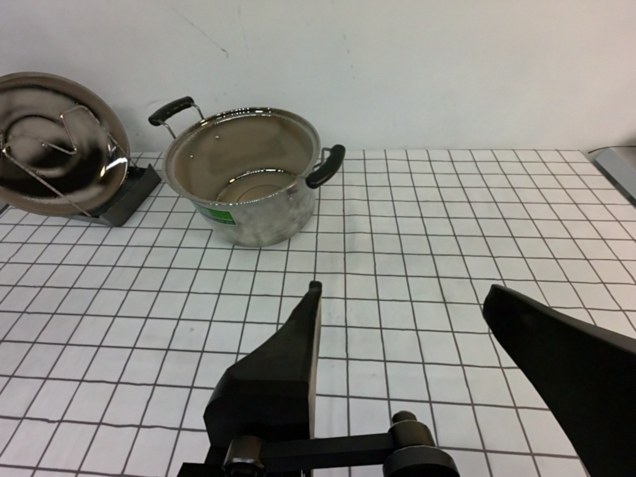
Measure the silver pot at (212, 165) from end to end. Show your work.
Physical size ≈ 27.9 cm
Endpoints: (153, 113), (314, 208)
Size in pixels = √((314 − 153)² + (208 − 113)²) = 187 px
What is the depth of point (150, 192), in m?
0.458
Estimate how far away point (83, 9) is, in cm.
33.5
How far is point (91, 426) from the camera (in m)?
0.257
